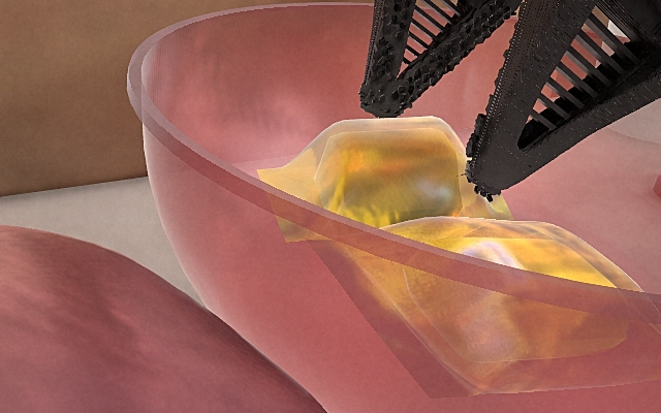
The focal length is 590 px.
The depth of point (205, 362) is 11.5cm.
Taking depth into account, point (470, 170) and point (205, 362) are 9.7cm apart.
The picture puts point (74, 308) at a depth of 11.8cm.
